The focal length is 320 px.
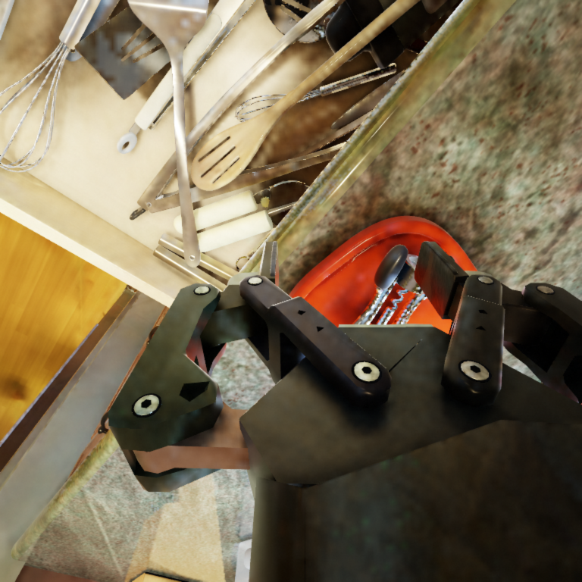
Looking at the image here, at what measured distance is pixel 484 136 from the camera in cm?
21.2

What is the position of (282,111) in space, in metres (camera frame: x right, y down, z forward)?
(-0.009, -0.175, 0.309)

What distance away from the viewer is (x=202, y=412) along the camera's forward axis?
0.071 metres

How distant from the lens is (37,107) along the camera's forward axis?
13.30 inches

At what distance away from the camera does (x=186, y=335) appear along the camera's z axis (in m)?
0.090

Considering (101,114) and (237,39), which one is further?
(101,114)

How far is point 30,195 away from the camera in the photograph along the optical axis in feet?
1.152

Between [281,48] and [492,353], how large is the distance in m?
0.297

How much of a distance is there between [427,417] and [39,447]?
916 mm

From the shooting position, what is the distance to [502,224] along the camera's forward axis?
245 millimetres

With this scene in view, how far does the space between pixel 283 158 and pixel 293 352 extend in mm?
318

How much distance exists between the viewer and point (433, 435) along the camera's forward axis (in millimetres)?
66

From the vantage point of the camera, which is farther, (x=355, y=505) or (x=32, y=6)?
(x=32, y=6)

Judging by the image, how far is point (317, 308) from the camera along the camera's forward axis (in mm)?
271

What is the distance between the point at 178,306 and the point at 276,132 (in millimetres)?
311

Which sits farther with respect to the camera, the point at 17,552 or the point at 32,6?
the point at 17,552

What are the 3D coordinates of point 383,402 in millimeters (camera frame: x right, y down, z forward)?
(21, 25, 72)
